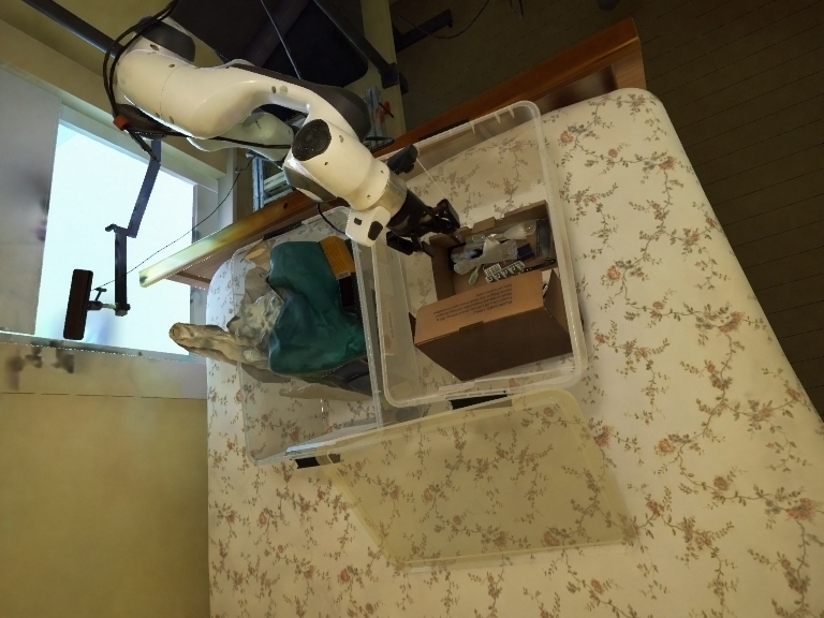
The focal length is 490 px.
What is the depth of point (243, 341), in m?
1.20
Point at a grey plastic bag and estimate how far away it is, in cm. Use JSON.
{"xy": [269, 307], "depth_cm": 124.6}
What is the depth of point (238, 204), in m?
2.24
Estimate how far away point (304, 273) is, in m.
1.14
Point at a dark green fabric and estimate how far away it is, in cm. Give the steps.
Position in the image: (313, 347)
Opposite edges: (287, 241), (331, 399)
Size in the image = sqrt((331 - 287)**2 + (399 - 241)**2) = 164 px
True size ~ 39.3 cm
Distance from the camera = focal length * true size / size in the image = 490 * 39.3 / 164 = 117.4 cm
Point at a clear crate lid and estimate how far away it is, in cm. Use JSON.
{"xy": [520, 466], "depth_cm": 90.1}
